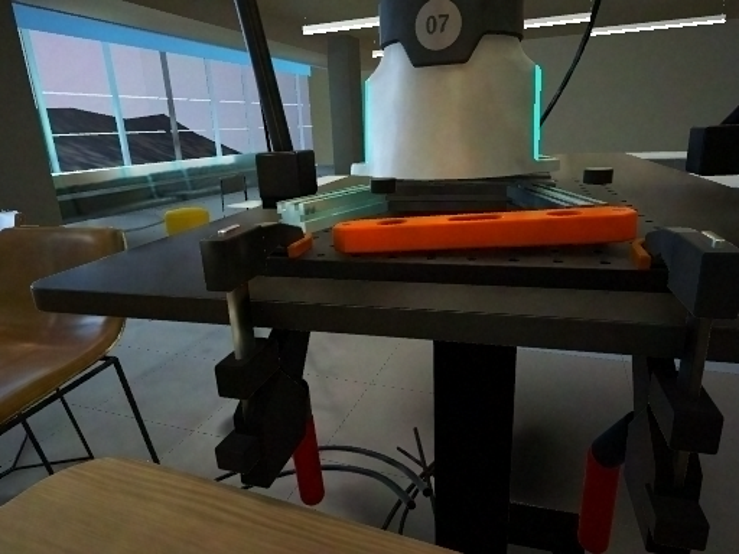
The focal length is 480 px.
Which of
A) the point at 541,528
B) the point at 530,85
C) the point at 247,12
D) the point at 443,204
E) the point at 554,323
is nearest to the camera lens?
the point at 554,323

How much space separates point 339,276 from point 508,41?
0.228 meters

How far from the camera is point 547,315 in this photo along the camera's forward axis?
0.804 ft

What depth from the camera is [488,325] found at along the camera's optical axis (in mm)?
253

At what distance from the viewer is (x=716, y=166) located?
57.8 cm

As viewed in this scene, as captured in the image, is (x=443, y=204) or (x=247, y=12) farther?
(x=247, y=12)

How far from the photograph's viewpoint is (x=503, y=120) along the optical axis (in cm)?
37.8

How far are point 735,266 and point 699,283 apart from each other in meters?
0.014

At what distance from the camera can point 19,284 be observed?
4.158 ft

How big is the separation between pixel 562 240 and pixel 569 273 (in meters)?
0.027

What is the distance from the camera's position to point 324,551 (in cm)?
26.4

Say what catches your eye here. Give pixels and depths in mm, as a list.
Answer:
- spirit level (552,222): 293 mm

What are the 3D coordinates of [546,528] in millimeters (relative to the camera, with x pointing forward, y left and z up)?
(1421, -518, -738)

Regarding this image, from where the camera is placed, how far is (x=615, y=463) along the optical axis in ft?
1.058

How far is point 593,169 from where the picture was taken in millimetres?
314

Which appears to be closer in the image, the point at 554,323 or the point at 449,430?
the point at 554,323

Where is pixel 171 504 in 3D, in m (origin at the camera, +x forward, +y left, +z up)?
(0.304, 0.124, -0.142)

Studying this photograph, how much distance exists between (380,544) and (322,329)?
0.401ft
